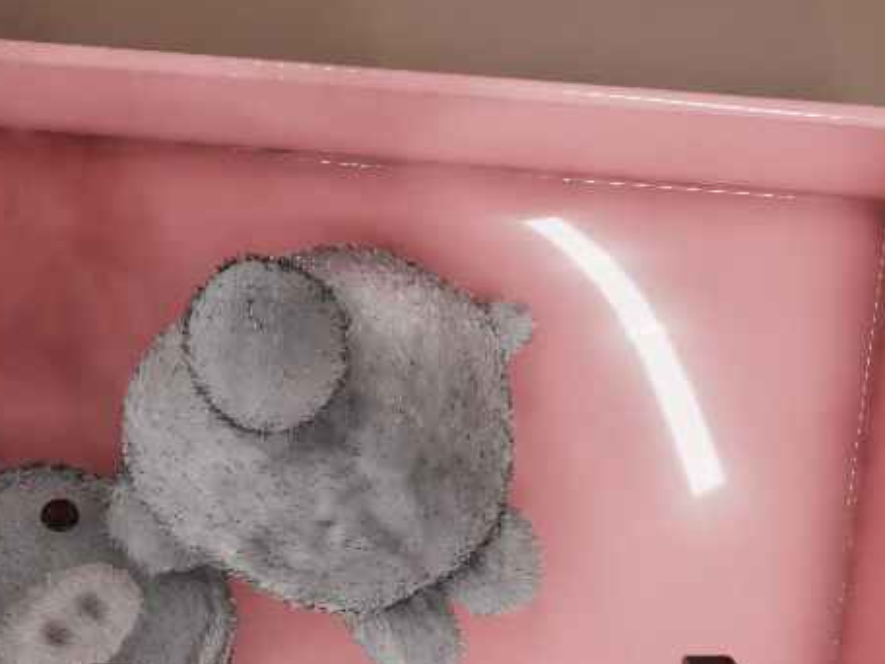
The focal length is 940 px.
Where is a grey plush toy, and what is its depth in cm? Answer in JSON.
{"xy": [332, 447], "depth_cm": 19.0}
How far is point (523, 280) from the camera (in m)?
0.264
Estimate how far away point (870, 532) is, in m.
0.258
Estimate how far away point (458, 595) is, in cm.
23.1
